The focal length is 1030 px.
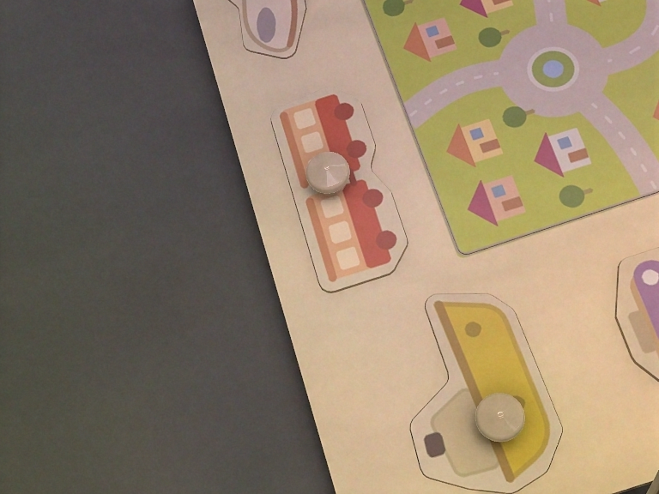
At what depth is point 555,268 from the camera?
0.919 ft

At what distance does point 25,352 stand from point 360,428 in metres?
0.102

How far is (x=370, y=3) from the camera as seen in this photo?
317 millimetres

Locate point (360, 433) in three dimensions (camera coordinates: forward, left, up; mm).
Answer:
(271, -8, -49)

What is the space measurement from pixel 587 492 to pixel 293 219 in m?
0.109

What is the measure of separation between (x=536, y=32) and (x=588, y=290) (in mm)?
81

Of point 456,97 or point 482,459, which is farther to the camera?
point 456,97

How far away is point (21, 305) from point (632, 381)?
17.4cm

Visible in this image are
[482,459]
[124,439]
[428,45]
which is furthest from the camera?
[428,45]

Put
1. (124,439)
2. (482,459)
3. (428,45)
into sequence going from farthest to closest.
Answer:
1. (428,45)
2. (124,439)
3. (482,459)

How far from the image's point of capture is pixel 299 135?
0.995 feet

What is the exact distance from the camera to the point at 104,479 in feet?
0.928

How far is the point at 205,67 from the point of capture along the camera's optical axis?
0.325 m

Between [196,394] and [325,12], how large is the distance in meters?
0.123

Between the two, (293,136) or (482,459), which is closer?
(482,459)

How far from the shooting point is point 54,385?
29.4 cm

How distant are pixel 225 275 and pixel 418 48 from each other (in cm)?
8.9

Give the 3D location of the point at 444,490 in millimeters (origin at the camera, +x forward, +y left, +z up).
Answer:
(263, -29, -62)

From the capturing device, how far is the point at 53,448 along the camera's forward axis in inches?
11.33

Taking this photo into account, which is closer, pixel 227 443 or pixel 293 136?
pixel 227 443

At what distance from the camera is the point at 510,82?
0.301 m

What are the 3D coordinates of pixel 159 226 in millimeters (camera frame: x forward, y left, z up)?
(308, 51, 6)

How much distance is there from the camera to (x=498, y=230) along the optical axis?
0.285 meters
